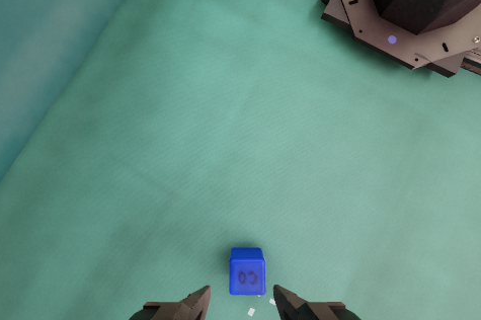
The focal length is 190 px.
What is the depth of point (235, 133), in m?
0.261
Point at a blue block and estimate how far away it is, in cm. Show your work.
Pixel: (244, 282)
Edge pixels: (229, 271), (265, 271)
Size in the image = 265 − 229 = 36 px
Real size ≈ 3.9 cm
Distance from the camera = focal length × real size ÷ size in the image = 190 × 3.9 ÷ 36 = 20.6 cm
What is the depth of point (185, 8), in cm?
28.0
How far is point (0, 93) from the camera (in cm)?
22.5
